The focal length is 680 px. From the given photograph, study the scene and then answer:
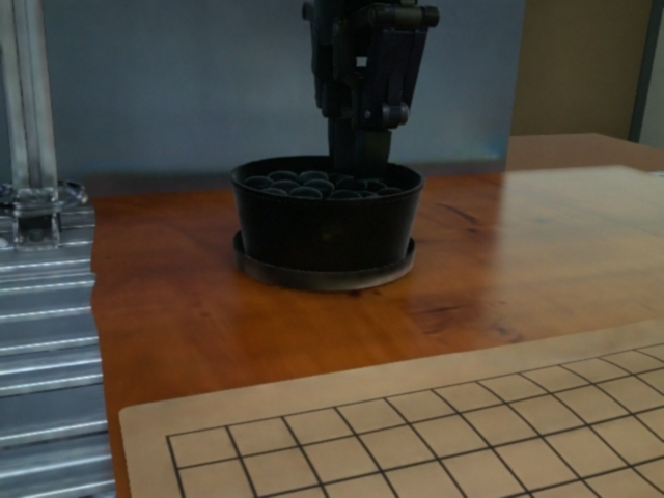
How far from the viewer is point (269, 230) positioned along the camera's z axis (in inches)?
16.02

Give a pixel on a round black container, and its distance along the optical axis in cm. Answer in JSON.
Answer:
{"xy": [315, 279], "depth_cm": 40.6}

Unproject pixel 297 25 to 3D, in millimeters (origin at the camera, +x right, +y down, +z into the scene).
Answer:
(-32, -203, 614)

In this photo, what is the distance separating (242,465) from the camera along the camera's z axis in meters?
0.239

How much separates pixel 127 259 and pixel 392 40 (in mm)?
225

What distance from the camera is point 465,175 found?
72.4 cm

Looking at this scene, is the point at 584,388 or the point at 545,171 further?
the point at 545,171

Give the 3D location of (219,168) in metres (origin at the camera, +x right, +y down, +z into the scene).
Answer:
(-0.105, -0.075, 0.632)

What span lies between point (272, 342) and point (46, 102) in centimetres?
26.0

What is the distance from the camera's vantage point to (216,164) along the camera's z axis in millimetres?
630

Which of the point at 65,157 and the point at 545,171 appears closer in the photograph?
the point at 65,157

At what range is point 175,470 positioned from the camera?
235 millimetres

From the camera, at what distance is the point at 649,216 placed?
596mm

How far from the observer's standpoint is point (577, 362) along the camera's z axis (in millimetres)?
321

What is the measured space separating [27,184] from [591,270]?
402 millimetres

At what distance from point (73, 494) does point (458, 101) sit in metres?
0.561

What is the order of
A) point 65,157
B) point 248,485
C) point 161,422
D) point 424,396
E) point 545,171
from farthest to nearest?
point 545,171 → point 65,157 → point 424,396 → point 161,422 → point 248,485

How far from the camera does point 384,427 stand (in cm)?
26.4
